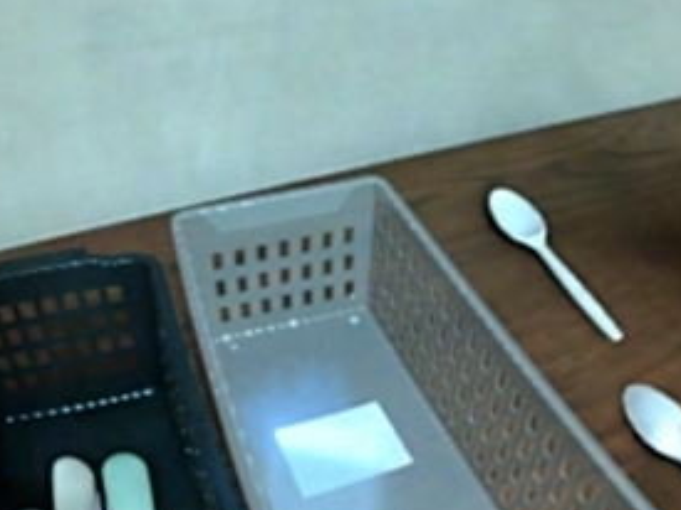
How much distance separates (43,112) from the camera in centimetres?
42.3

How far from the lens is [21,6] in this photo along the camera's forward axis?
37.4 cm

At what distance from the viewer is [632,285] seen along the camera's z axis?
44.5cm

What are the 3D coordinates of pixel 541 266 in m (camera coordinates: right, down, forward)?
(0.147, 0.010, 0.465)

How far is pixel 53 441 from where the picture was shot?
0.325m

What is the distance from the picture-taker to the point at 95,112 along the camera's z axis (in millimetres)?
441

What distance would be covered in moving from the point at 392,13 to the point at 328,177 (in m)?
0.150

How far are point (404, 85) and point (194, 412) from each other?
38.6cm

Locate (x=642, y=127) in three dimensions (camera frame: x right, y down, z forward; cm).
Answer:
(34.0, -14.1, 67.0)

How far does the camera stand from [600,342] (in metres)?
0.399

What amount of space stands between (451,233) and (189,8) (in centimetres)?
25.8

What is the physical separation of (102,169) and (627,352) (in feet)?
1.287

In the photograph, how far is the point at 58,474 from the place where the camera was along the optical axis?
0.293m

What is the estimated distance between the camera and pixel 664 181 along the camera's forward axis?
0.570 m
